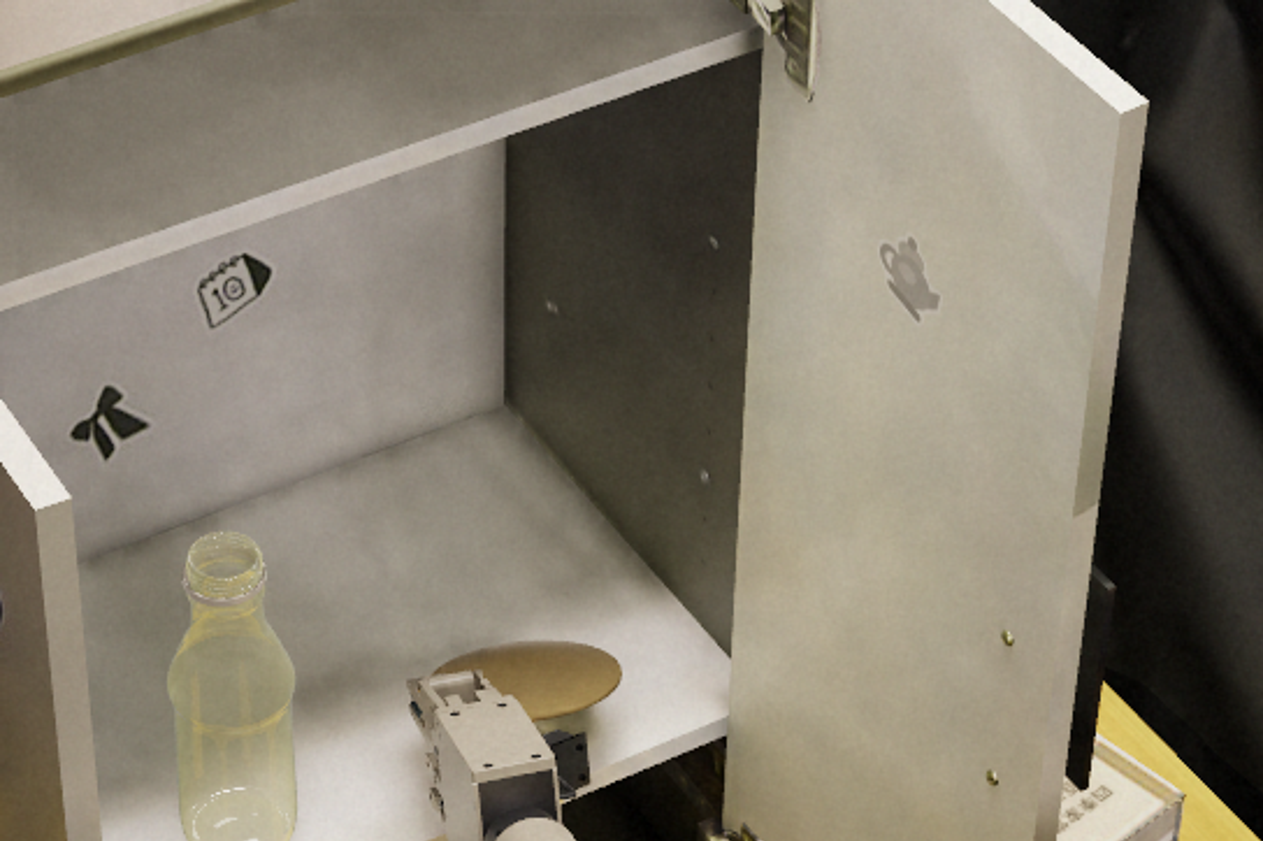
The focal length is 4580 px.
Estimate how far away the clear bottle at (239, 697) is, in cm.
219.5
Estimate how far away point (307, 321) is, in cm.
242.6
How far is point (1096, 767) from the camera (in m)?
2.635
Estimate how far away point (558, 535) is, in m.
2.468
